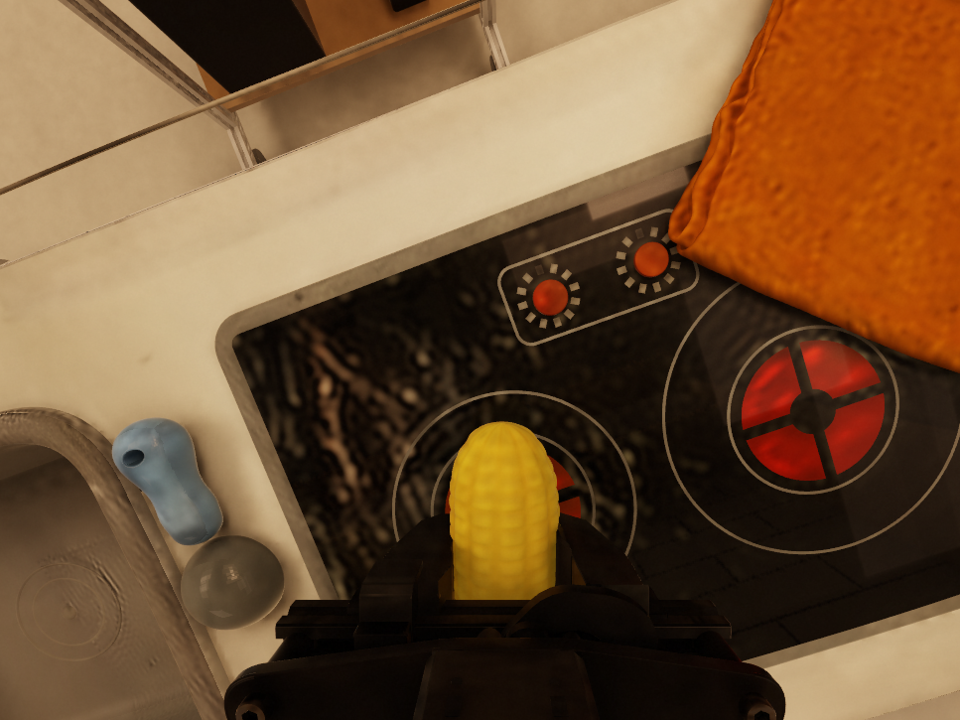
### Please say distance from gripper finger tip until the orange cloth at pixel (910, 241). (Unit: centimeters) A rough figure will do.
16 centimetres

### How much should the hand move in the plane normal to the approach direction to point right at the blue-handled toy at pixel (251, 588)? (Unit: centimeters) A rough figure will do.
9 centimetres to the left; 2 centimetres down

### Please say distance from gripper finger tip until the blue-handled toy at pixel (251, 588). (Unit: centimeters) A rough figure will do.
9 centimetres

